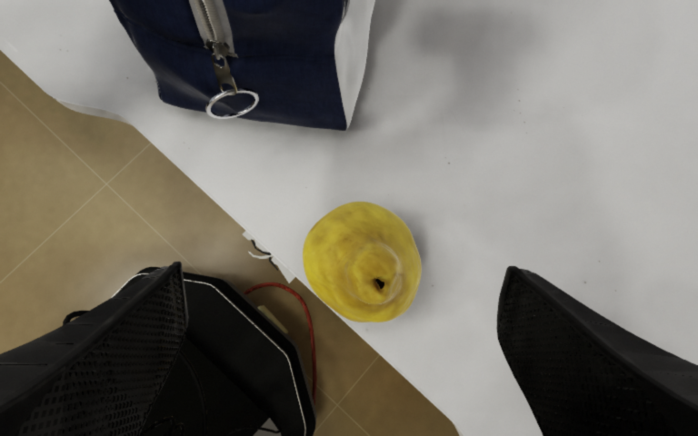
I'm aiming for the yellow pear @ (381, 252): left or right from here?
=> Right
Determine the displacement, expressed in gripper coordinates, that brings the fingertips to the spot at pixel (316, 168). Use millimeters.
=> Left by 19 millimeters; down by 12 millimeters; forward by 168 millimeters
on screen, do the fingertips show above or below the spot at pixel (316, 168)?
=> Below
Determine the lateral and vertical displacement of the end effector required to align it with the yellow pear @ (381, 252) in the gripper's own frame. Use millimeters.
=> Right by 18 millimeters; down by 20 millimeters
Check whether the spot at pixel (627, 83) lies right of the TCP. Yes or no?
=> Yes
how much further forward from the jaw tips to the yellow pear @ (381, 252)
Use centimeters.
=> ~6.2 centimeters
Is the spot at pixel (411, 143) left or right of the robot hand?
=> Right
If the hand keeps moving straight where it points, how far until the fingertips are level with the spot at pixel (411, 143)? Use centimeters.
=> ~18.0 centimeters
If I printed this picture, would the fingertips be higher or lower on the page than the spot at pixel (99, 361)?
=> Higher
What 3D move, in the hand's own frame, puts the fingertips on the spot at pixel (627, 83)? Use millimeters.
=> Right by 217 millimeters; up by 42 millimeters; forward by 212 millimeters
